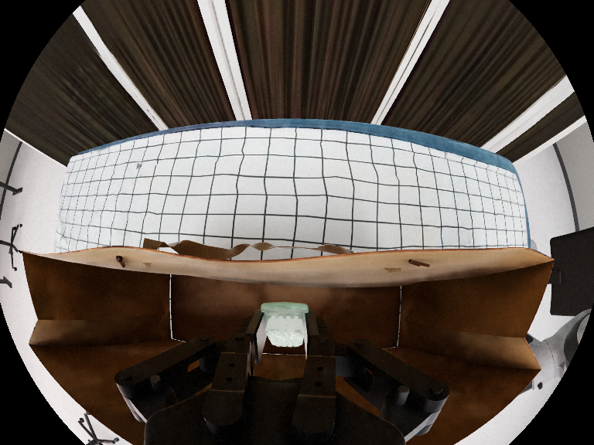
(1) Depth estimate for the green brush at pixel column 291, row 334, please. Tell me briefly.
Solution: Around 13.4cm.
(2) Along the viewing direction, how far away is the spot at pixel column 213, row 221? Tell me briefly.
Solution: Depth: 33.8cm.
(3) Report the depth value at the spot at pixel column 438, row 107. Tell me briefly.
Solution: About 56.1cm from the camera.
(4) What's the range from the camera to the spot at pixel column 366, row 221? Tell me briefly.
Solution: 34.0cm, roughly.
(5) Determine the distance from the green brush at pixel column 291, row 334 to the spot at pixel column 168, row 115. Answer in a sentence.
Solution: It comes to 104.4cm.
